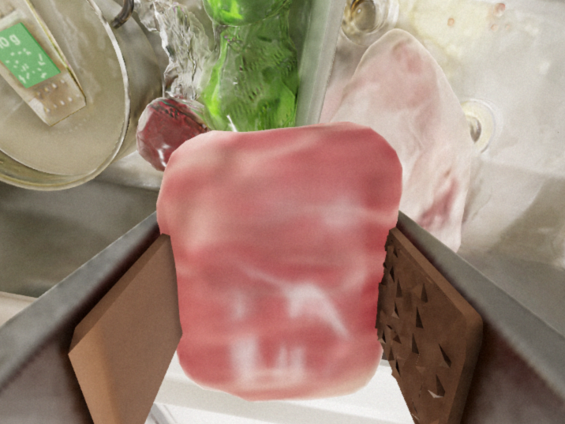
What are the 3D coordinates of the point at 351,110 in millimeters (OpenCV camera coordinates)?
(69, -100, 309)

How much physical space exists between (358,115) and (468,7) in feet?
0.852

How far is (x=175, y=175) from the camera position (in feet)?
0.198

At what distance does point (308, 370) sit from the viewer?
0.075 metres

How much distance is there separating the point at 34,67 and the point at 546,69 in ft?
2.110

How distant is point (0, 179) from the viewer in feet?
1.252

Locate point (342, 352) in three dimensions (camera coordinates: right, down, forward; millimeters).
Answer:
(14, 32, 71)

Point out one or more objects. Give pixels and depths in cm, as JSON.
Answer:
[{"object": "rectangular beige box", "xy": [49, 97], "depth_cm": 37.1}, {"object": "small packet", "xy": [28, 66], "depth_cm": 34.8}]

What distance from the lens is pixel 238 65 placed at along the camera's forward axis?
0.336 meters

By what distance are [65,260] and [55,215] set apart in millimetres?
100

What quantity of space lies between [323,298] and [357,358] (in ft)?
0.065

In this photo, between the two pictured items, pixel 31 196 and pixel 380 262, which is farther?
pixel 31 196

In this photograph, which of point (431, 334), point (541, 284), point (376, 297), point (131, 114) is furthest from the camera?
point (541, 284)

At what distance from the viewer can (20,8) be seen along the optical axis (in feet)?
1.074

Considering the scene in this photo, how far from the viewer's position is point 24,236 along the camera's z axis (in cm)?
33.2

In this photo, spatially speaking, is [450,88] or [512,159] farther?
[512,159]

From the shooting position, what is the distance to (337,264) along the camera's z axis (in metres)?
0.064

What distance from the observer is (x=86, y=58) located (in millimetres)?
365
